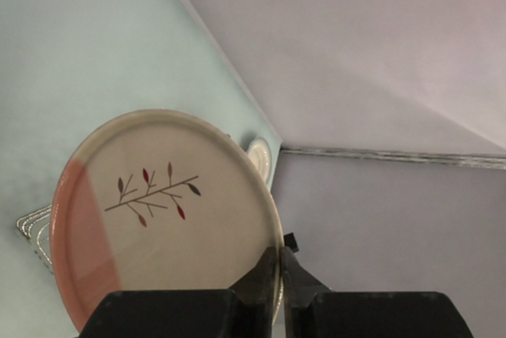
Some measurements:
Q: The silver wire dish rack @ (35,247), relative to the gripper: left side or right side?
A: left
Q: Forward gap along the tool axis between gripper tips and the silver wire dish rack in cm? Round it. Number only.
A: 7
